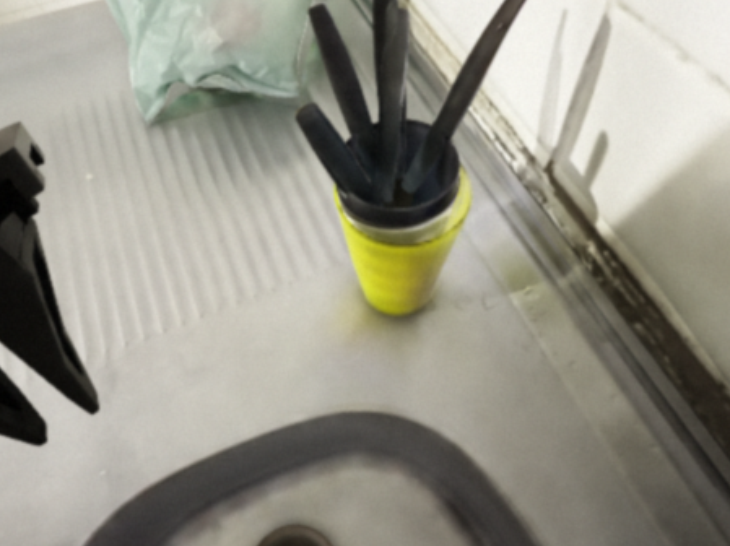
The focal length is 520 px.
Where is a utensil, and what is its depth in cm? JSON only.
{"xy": [345, 67], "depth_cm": 26.8}
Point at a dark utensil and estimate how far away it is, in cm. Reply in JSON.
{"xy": [397, 46], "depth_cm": 26.6}
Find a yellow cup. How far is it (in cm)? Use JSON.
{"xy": [387, 286], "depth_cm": 33.8}
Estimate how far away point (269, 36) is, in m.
0.422
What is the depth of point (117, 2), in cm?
45.9
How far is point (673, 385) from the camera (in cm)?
31.3
